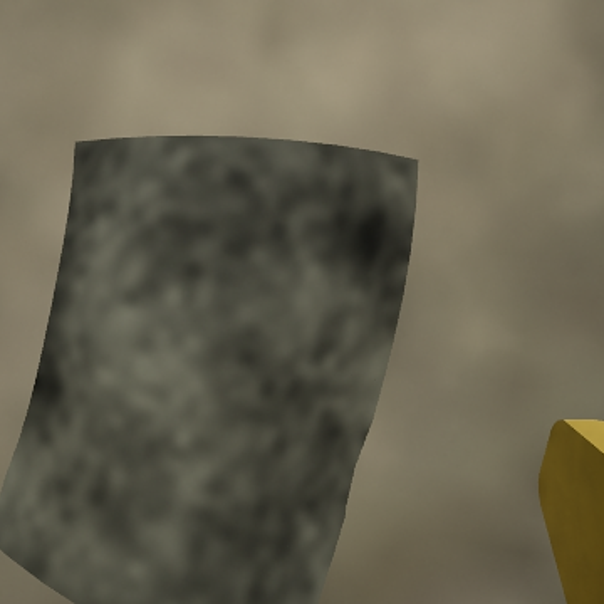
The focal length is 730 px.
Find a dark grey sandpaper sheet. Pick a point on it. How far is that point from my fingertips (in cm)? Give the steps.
Where the fingertips would meet: pixel (249, 450), depth ~ 9.9 cm
Dark grey sandpaper sheet: pixel (193, 343), depth ~ 10.2 cm
Forward = object depth - fingertip depth = 10.2 - 9.9 = 0.3 cm
Right of the fingertips ~ -0.8 cm
Down from the fingertips ~ -1.4 cm
Total distance = sqrt(forward**2 + right**2 + down**2) = sqrt(0.3**2 + (-0.8)**2 + (-1.4)**2) = 1.6 cm
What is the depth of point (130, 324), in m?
0.103
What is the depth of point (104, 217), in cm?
10.7
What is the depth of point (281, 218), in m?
0.100
